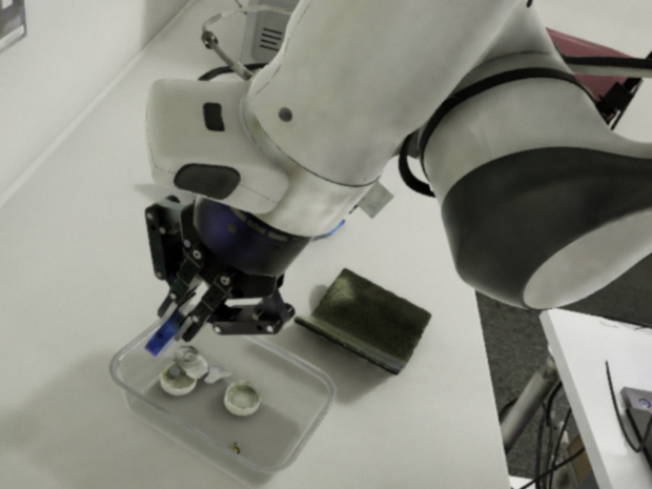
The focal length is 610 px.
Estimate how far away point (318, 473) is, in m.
0.523
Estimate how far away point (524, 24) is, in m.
0.302
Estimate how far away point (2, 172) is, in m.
0.682
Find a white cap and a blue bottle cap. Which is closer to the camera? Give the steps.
White cap: pixel (247, 402), depth: about 55.7 cm
Blue bottle cap: pixel (158, 343), depth: about 46.0 cm
Comparison: 46.0 < 55.7
Answer: blue bottle cap
